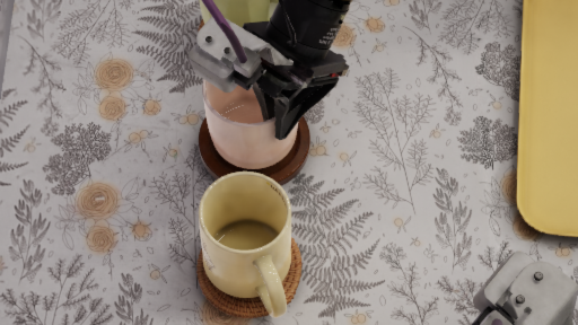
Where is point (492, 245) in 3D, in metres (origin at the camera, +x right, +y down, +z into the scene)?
(0.194, 0.079, 1.155)

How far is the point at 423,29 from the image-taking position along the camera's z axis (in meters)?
1.281

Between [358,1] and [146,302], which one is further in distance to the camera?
[358,1]

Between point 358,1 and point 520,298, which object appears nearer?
point 520,298

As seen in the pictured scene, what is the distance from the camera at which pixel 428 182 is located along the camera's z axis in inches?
46.80

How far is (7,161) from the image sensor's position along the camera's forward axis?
119.6 centimetres

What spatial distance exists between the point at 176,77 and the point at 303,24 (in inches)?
10.68

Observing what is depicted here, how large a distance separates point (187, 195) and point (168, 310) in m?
0.122

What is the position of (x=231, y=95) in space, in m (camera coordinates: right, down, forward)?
(-0.056, -0.066, 1.188)

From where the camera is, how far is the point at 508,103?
123.6 centimetres

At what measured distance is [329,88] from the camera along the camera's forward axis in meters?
1.089

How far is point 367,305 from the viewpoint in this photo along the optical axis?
1123 mm

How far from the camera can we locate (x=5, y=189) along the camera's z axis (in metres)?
1.181

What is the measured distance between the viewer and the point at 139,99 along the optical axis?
1.234 metres

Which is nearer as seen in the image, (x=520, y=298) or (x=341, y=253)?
(x=520, y=298)

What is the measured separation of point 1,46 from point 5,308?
30.7cm

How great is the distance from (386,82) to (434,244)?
0.618 ft
